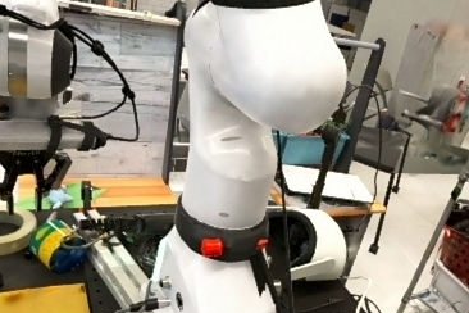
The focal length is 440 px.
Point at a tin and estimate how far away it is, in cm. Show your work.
Pixel: (46, 245)
Opposite edges: (38, 227), (78, 266)
Size in pixels = sqrt((78 - 38)^2 + (266 - 227)^2) = 56 px
Actual size ≈ 8.6 cm
Depth = focal length * actual size / size in pixels = 440 * 8.6 / 56 = 67.6 cm
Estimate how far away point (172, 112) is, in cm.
123.5
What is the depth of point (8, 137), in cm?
57.2
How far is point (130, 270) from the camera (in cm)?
65.1
